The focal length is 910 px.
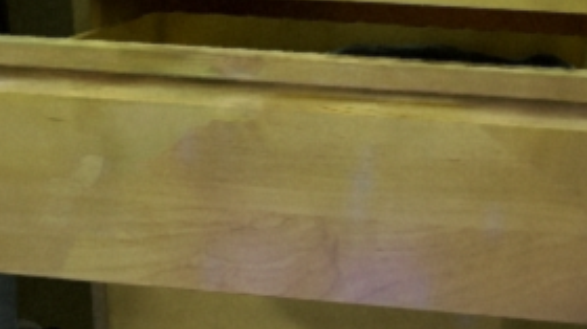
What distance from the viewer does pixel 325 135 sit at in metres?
0.705

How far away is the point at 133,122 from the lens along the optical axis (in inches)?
29.01

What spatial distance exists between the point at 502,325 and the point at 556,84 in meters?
0.505

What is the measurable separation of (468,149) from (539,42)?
510 millimetres

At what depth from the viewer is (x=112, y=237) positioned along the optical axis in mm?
770

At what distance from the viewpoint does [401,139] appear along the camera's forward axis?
2.272ft

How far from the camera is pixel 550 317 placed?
27.80 inches

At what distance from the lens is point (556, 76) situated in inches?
25.72

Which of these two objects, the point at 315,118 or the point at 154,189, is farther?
the point at 154,189

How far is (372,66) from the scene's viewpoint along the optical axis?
68.2 centimetres

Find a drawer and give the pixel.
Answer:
[451, 166]

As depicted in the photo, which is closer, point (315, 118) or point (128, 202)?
point (315, 118)

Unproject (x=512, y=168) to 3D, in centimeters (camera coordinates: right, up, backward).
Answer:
(16.7, -0.3, -67.9)

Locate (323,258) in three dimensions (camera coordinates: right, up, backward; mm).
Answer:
(25, -76, -734)

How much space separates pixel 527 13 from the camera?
58.99 inches

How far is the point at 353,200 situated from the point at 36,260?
0.280 m

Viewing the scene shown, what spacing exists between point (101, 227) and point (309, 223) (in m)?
0.175
